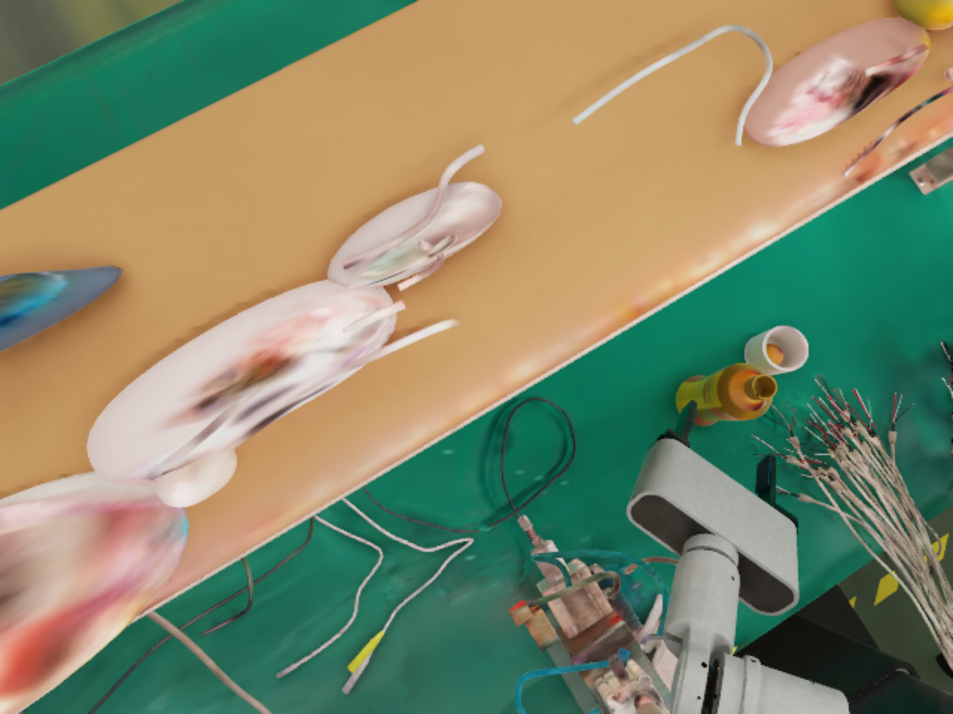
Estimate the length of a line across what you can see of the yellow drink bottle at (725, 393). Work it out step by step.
Physical size ≈ 6.4 cm
Endpoints: (722, 369), (730, 420)
Size in the image = √((730 - 722)² + (420 - 369)²) = 52 px
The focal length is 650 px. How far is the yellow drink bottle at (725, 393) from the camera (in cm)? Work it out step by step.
Depth = focal length × physical size / size in the image = 650 × 6.4 / 52 = 80.0 cm
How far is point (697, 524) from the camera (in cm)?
56.7
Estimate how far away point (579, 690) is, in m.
0.838
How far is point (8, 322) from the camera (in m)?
0.422
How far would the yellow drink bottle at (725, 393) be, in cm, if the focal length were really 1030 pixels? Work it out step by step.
Depth = focal length × physical size / size in the image = 1030 × 6.4 / 52 = 126.8 cm
